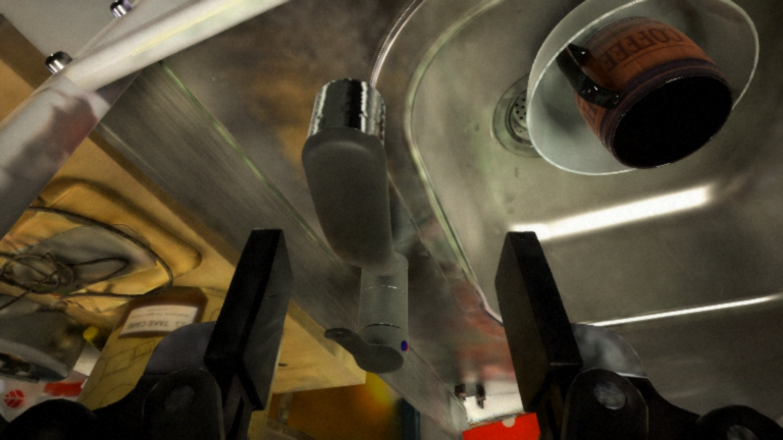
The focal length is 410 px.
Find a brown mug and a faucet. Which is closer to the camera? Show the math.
Brown mug: at (640, 104), depth ≈ 39.3 cm
Faucet: at (349, 219), depth ≈ 13.4 cm
Depths: 13.4 < 39.3
Answer: faucet
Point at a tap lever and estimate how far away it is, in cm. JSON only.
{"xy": [385, 360], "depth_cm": 31.1}
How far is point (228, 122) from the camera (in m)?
0.28
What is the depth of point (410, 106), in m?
0.26
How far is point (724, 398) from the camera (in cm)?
67.1
